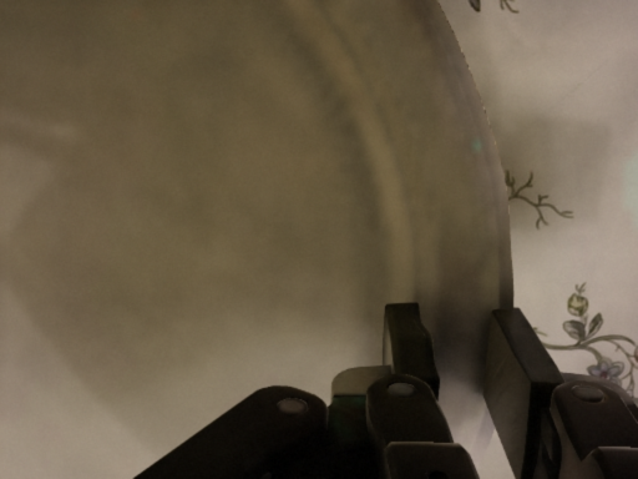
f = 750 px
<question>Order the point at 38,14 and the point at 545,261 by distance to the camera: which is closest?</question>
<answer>The point at 38,14</answer>
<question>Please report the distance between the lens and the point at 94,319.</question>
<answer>Around 222 mm</answer>
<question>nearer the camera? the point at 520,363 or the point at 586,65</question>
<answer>The point at 520,363</answer>
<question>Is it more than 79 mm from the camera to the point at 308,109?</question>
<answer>Yes</answer>
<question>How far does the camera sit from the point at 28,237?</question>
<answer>Around 222 mm</answer>
